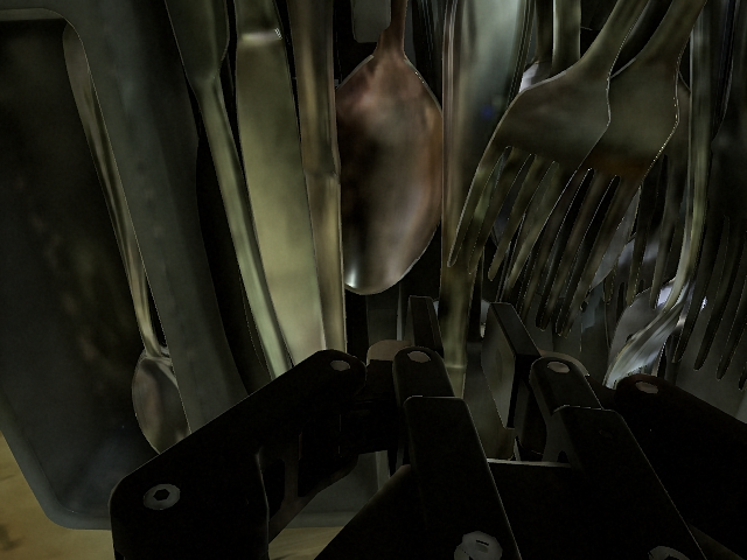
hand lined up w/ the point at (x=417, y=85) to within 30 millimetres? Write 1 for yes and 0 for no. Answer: 0
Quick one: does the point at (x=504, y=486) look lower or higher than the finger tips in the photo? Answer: Lower
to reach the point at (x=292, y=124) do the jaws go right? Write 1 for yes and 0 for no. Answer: 0
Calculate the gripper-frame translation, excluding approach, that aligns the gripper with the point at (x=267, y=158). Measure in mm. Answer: 58 millimetres to the left, 52 millimetres up
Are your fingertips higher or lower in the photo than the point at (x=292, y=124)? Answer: Lower
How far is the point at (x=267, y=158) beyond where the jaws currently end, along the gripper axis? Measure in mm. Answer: About 7 millimetres
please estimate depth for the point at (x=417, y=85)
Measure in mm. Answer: About 150 millimetres
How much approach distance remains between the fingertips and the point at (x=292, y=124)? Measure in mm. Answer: About 5 millimetres
